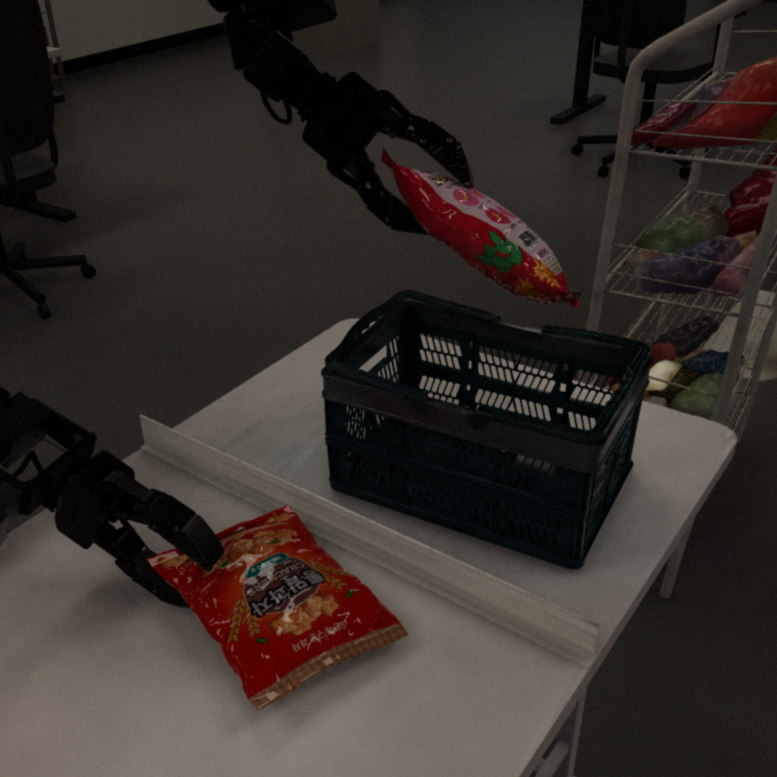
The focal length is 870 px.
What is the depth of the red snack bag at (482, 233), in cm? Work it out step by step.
True size ~ 22.6 cm
Edge pixels: (381, 158), (578, 304)
Apparent size = sqrt((578 - 381)**2 + (304 - 158)**2) = 245 px
Depth = focal length * true size / apparent size = 870 * 22.6 / 245 = 80.3 cm
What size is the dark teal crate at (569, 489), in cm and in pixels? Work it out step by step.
True size ~ 35.9 cm
Edge pixels: (322, 391), (632, 461)
Apparent size = sqrt((632 - 322)**2 + (461 - 391)**2) = 318 px
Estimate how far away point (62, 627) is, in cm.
85.5
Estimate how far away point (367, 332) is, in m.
1.004
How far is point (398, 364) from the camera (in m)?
1.086
